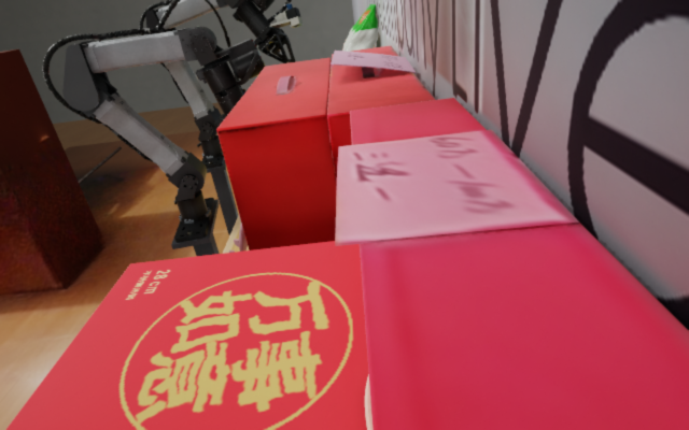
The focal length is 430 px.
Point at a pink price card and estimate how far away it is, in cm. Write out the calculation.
Location: (394, 180)
Opposite edges: (336, 195), (536, 176)
Size in pixels = √((536 − 336)² + (195 − 176)²) = 201 px
Real size ≈ 9.8 cm
Distance = focal length × real size / size in pixels = 430 × 9.8 / 201 = 21.0 cm
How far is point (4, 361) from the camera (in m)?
1.748
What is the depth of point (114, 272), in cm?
224.9
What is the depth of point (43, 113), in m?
2.158
